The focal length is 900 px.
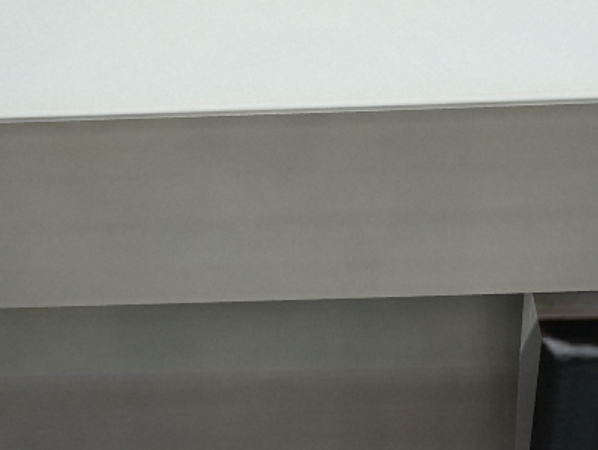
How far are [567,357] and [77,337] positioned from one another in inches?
3.33

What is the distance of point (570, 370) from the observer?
131 millimetres

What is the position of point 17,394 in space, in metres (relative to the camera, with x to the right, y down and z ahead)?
(-0.053, 0.032, 0.172)

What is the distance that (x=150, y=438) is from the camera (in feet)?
0.59

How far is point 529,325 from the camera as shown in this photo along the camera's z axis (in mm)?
139

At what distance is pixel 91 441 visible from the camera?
18.1cm

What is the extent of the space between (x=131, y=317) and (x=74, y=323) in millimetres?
10

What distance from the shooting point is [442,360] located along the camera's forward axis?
0.534 feet

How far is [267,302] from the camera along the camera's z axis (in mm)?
154

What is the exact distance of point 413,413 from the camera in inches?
6.80

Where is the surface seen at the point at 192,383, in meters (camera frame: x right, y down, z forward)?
(-0.020, 0.030, 0.169)

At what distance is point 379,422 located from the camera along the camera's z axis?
17.5 cm

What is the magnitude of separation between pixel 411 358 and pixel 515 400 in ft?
0.08

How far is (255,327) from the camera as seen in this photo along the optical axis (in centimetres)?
15.8

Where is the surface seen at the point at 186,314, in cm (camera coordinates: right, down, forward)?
(-2.0, 1.5, 15.7)

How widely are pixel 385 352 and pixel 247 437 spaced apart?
3.6 cm
